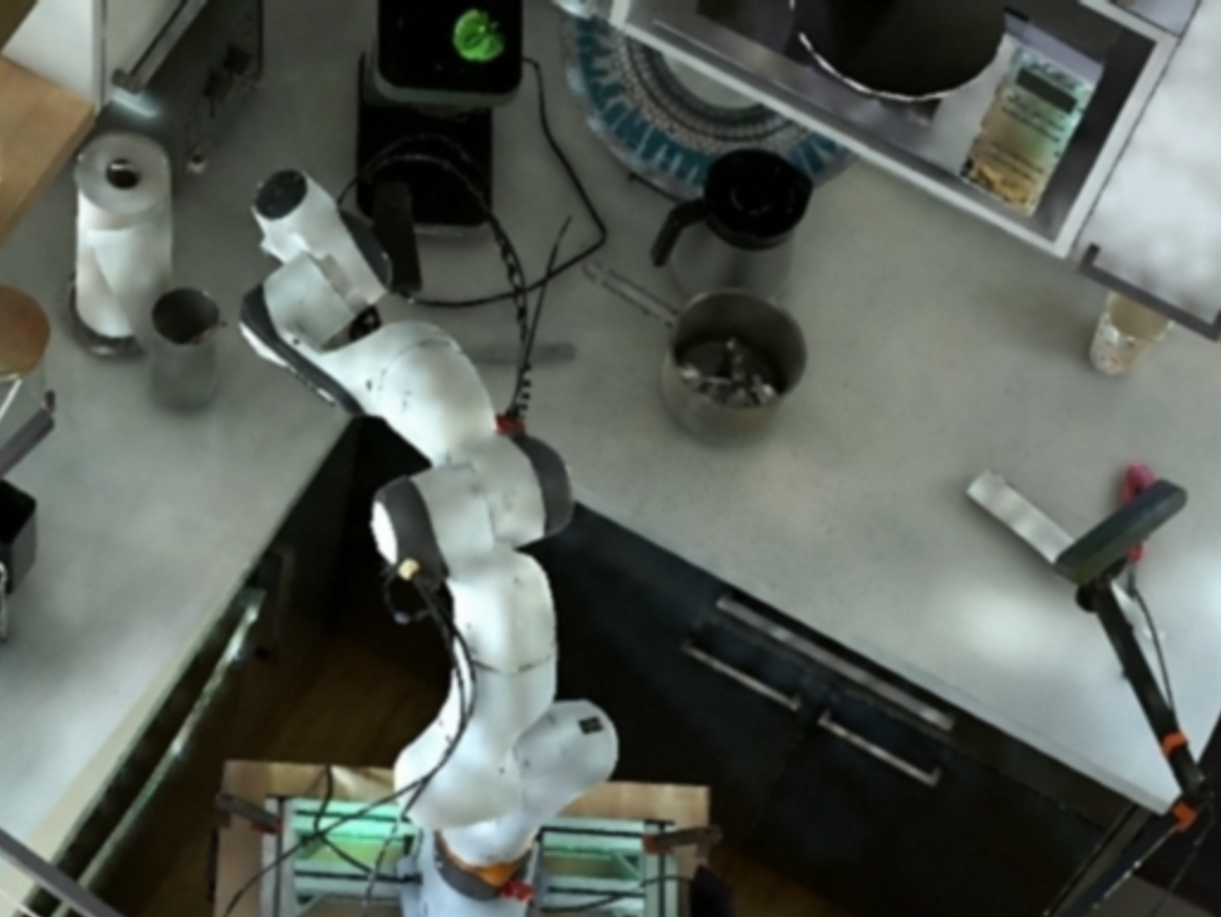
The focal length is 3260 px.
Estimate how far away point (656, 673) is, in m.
4.379
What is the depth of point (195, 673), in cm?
399.5
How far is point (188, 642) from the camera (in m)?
3.890
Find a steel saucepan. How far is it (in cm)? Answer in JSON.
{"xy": [770, 324], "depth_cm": 407.9}
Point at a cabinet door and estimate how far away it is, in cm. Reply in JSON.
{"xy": [941, 842], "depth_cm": 436.3}
